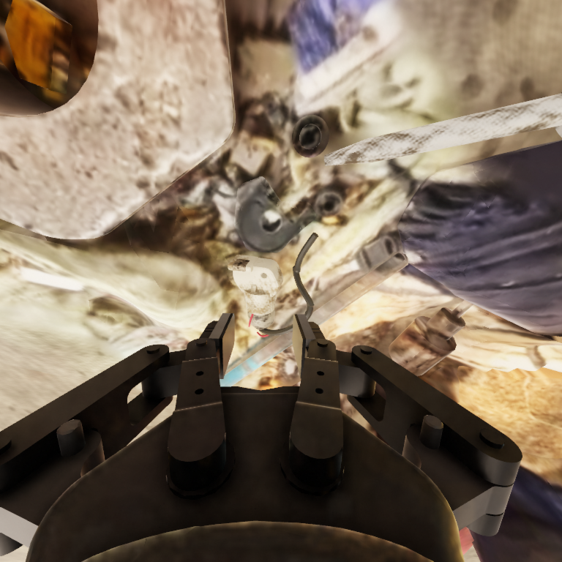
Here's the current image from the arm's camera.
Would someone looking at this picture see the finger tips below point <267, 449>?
No.
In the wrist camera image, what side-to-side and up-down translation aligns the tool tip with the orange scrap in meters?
Move 0.123 metres left and 0.173 metres up.
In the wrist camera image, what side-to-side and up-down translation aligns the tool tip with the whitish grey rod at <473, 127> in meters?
Move 0.128 metres right and 0.121 metres up.
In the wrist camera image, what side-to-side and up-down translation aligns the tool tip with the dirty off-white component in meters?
Move 0.003 metres left and 0.019 metres up.
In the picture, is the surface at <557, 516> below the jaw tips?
Yes.
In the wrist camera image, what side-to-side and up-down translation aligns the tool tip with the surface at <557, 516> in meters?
Move 0.266 metres right and 0.197 metres down.
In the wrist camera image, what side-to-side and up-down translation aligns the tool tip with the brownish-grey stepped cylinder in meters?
Move 0.154 metres right and 0.047 metres down.
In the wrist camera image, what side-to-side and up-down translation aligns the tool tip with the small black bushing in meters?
Move 0.033 metres right and 0.129 metres up.
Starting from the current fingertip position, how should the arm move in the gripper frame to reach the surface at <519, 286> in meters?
Go 0.178 metres right, 0.022 metres up and 0.016 metres forward.
